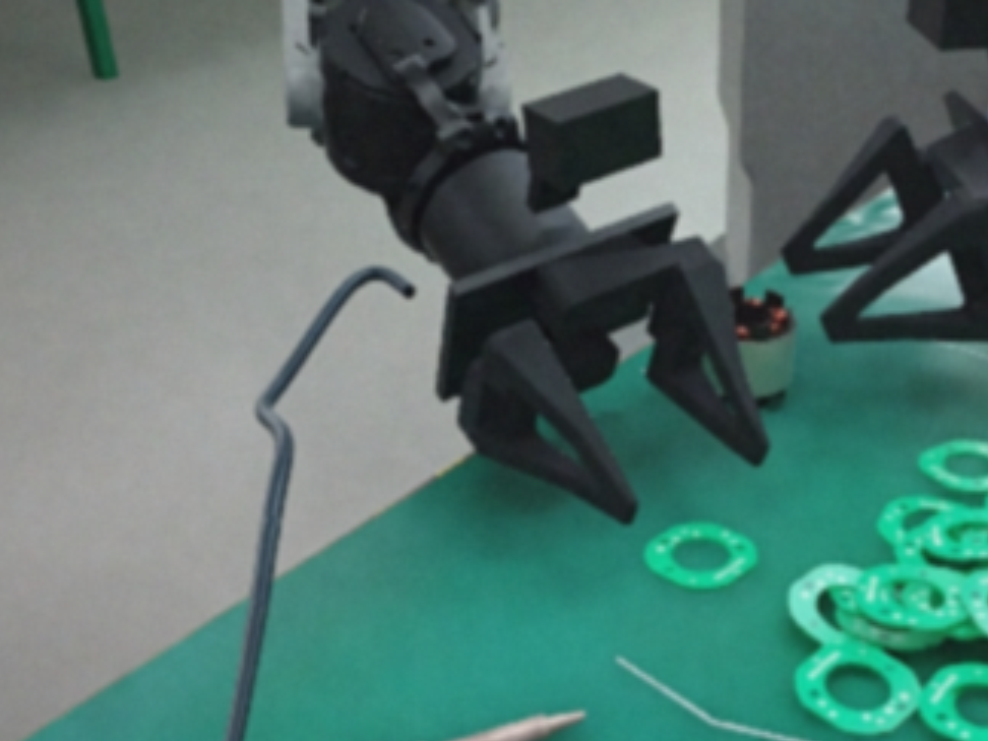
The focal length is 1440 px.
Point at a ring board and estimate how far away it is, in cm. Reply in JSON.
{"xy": [907, 696], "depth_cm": 48.9}
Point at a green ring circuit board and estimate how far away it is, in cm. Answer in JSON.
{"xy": [705, 580], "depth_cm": 54.2}
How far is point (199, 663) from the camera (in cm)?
50.3
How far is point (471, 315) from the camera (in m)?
0.539
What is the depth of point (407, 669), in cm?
50.2
